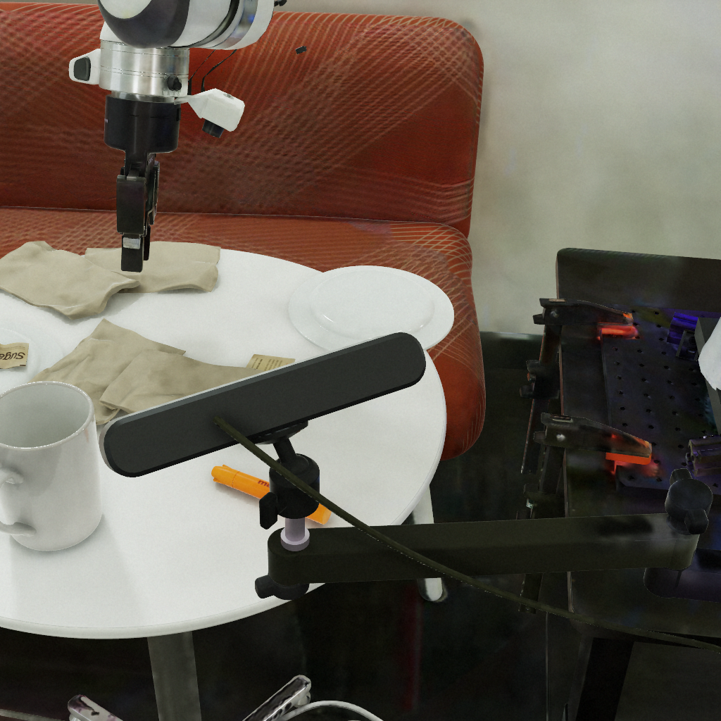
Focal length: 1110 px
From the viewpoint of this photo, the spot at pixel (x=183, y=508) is 1.00 meters away.
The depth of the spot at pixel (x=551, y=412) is 2.31 meters.
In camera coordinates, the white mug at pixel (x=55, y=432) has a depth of 0.98 meters.
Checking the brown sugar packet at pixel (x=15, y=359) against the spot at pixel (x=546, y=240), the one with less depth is the brown sugar packet at pixel (x=15, y=359).
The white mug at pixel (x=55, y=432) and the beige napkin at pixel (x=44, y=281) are 0.37 meters apart.
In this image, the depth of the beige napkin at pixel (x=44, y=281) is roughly 1.29 meters.
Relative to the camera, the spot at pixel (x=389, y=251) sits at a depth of 1.90 meters.
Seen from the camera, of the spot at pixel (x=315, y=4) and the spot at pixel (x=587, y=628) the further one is the spot at pixel (x=315, y=4).
